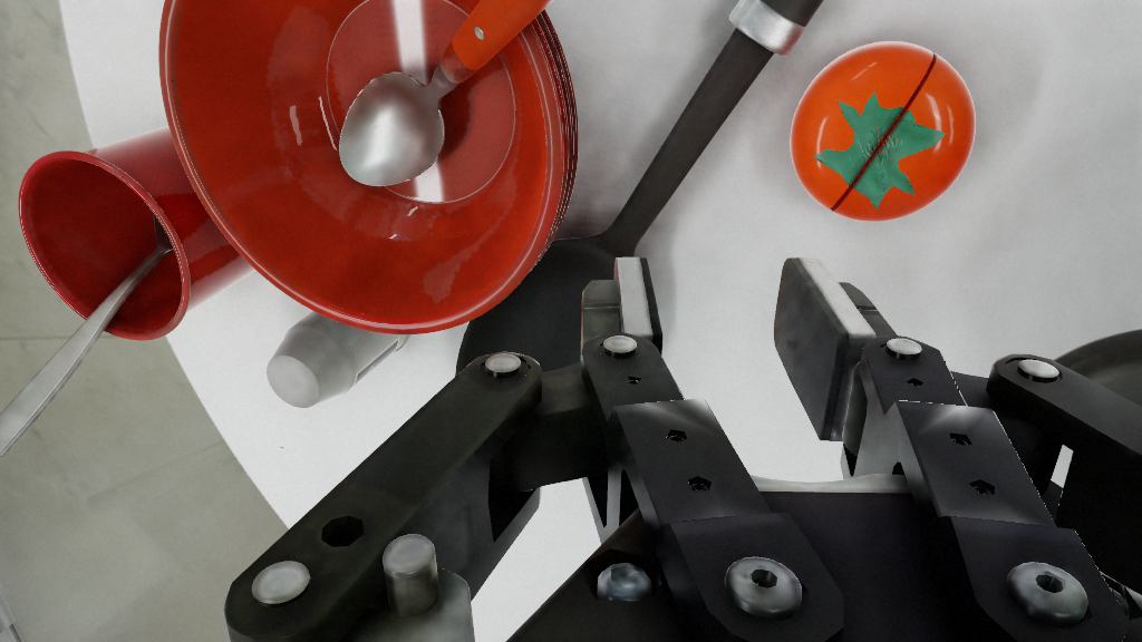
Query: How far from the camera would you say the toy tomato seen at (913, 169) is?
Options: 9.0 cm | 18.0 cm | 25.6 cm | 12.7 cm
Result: 25.6 cm
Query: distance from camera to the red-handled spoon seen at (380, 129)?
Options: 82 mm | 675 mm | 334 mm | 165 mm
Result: 334 mm
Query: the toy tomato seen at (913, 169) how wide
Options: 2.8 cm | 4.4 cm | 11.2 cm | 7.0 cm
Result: 2.8 cm
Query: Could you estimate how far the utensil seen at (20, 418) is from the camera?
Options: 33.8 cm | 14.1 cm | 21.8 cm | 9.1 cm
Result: 33.8 cm
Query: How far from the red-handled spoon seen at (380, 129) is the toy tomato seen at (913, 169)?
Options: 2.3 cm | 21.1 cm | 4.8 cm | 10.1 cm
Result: 21.1 cm
